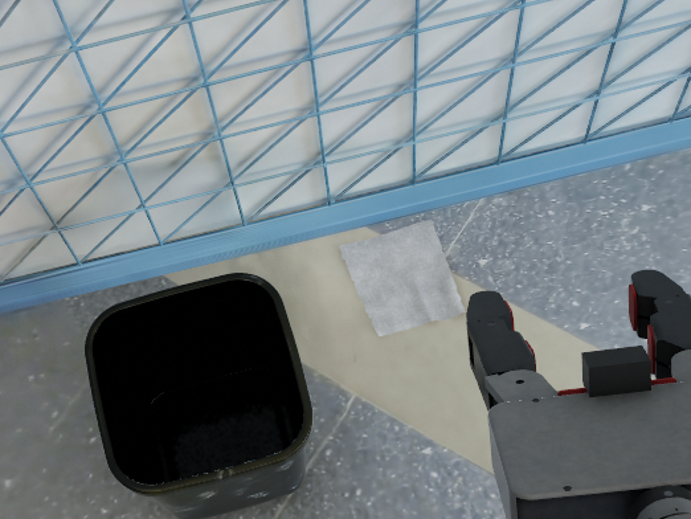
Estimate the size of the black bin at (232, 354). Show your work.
Real span ~ 22.2 cm
Edge pixels: (97, 425), (304, 374)
Span in pixels = sqrt((304 - 97)**2 + (425 - 374)**2) = 213 px
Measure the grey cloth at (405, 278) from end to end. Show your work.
Real span ~ 11.8 cm
Edge pixels: (359, 294), (447, 264)
Span in pixels = sqrt((447 - 359)**2 + (294 - 264)**2) = 93 px
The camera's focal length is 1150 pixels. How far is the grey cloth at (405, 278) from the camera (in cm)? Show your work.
Distance = focal length * real span / span in pixels = 1150 * 11.8 / 93 = 145.9 cm
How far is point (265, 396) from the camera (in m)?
1.427
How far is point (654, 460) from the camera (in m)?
0.701
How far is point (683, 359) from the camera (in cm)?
80.2
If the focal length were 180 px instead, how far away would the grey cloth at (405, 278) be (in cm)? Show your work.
Distance = focal length * real span / span in pixels = 180 * 11.8 / 93 = 22.8 cm
